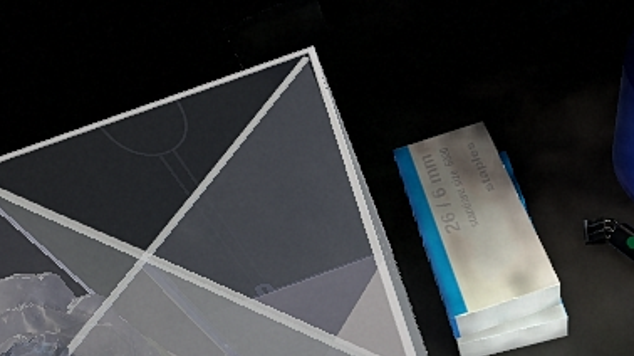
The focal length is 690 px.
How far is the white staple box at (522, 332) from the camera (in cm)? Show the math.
Physical size ≈ 5.5 cm
Endpoints: (461, 355), (566, 316)
Size in pixels = √((566 - 461)² + (355 - 316)²) = 112 px
Distance = focal length × physical size / size in pixels = 690 × 5.5 / 112 = 33.9 cm
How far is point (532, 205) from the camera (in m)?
0.396
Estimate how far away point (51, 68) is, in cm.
57.2
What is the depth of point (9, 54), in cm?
59.7
